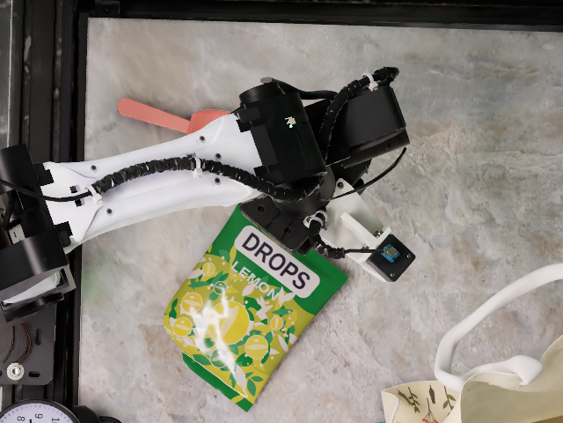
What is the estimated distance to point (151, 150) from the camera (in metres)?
1.20

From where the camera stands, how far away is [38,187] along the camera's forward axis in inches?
45.47

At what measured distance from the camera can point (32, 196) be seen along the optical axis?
44.88 inches

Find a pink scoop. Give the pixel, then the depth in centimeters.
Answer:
(136, 110), 161.0 centimeters

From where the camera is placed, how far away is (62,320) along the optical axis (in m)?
1.60

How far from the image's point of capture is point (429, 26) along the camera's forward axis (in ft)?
5.49

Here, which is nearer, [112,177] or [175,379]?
[112,177]

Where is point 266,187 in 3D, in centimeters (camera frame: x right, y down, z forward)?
(-1.1, -1.8, 123.1)

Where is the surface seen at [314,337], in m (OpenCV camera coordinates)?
(0.032, 0.122, 1.616)

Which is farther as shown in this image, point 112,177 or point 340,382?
point 340,382

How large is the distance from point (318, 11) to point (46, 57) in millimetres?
289

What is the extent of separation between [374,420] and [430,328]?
4.17 inches

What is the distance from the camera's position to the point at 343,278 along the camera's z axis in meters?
1.61

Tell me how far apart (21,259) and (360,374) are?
553mm

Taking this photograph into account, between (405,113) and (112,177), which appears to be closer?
(112,177)

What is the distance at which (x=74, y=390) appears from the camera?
1.60m

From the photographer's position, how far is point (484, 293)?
163.4cm

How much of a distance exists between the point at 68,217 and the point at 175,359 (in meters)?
0.47
